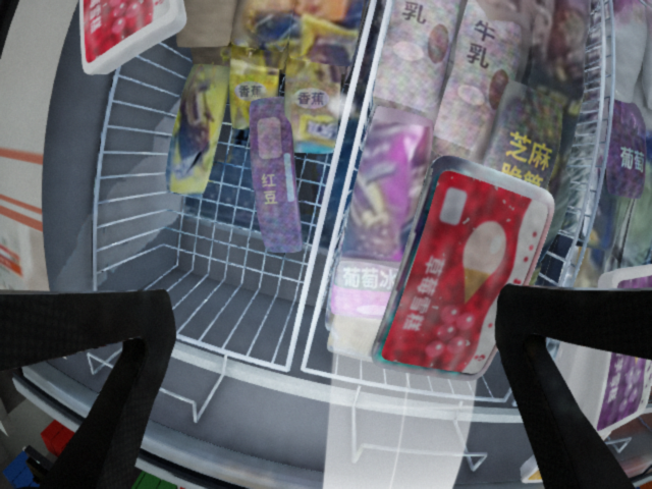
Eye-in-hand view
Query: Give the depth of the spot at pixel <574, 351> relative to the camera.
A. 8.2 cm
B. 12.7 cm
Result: B. 12.7 cm
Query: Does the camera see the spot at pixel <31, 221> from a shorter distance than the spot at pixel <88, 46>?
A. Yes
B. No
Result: B. No
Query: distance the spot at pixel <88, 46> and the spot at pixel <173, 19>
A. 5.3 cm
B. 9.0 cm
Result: A. 5.3 cm
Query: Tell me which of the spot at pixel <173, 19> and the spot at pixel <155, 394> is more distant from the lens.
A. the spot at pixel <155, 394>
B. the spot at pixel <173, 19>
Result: B. the spot at pixel <173, 19>
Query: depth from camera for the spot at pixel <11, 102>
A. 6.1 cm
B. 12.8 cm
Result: B. 12.8 cm
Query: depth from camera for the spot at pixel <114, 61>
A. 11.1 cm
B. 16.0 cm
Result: A. 11.1 cm
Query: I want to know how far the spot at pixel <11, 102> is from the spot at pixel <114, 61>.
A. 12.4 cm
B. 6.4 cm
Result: A. 12.4 cm
